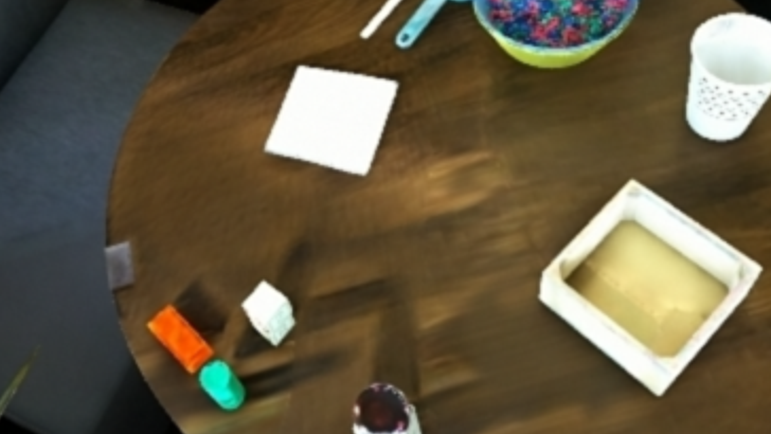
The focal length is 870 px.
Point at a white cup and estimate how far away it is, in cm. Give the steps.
Position in the image: (744, 47)
Edges: (736, 137), (745, 15)
Size in pixels = √((745 - 736)² + (137 - 15)²) = 122 px
True size ≈ 12.5 cm
Depth = focal length · true size / size in pixels = 870 · 12.5 / 122 = 89.1 cm
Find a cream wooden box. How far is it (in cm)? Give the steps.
Position in the image: (661, 301)
Edges: (595, 343), (694, 222)
Size in pixels = √((694 - 595)² + (343 - 222)²) = 156 px
True size ≈ 14.1 cm
Depth = focal length · true size / size in pixels = 870 · 14.1 / 156 = 78.6 cm
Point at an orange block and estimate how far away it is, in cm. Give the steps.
Position in the image: (195, 356)
Edges: (158, 315), (203, 363)
Size in pixels = √((203 - 158)² + (363 - 315)²) = 66 px
True size ≈ 6.4 cm
Depth = focal length · true size / size in pixels = 870 · 6.4 / 66 = 84.4 cm
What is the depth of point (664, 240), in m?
0.835
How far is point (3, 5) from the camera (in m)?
1.961
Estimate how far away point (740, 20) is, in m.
0.840
